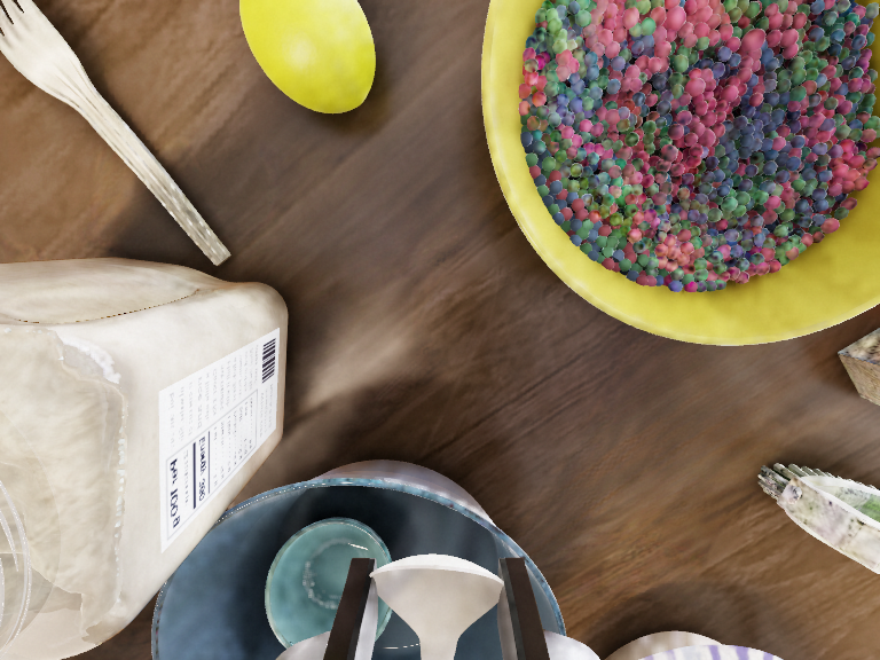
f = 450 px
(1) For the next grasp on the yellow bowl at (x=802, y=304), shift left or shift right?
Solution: right
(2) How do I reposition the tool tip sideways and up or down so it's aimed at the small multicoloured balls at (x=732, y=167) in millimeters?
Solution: right 117 mm; up 128 mm
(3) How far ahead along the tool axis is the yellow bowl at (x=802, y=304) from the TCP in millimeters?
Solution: 46 mm
